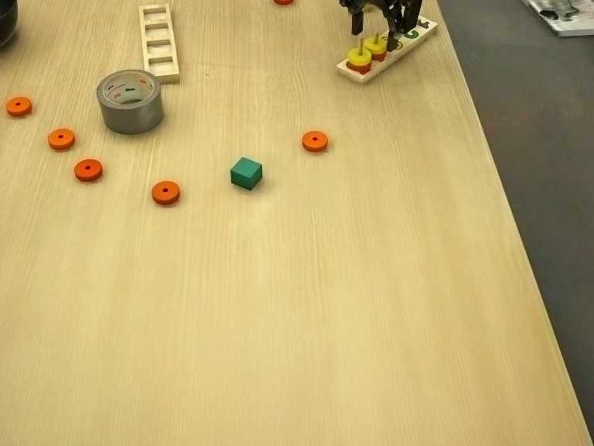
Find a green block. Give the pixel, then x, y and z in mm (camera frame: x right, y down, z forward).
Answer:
(244, 173), at (-70, -67, 939)

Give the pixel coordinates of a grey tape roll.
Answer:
(111, 86)

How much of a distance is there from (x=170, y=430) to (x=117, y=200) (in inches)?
13.57

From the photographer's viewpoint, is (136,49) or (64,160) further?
(136,49)

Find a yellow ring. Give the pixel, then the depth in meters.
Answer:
(355, 57), 1.106 meters

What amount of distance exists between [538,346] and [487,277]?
0.347ft

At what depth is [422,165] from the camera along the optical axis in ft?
3.25

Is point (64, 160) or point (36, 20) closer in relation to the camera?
point (64, 160)

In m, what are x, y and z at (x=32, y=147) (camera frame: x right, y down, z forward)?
(-0.380, -0.109, 1.007)

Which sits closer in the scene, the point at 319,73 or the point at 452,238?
the point at 452,238

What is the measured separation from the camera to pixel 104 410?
0.73 metres

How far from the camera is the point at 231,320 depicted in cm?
80.8

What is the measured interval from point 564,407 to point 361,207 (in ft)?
1.15

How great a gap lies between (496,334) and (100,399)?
0.44 m

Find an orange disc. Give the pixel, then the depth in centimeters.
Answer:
(315, 143), 100.2 centimeters

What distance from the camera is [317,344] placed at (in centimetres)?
78.8

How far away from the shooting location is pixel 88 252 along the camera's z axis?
87.6 cm

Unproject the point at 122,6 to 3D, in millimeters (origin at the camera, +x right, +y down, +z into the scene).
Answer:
(-316, -392, 1266)

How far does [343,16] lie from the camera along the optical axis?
125.1cm

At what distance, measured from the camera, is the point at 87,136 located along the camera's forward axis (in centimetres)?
102.4

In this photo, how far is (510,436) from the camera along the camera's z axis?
716 millimetres
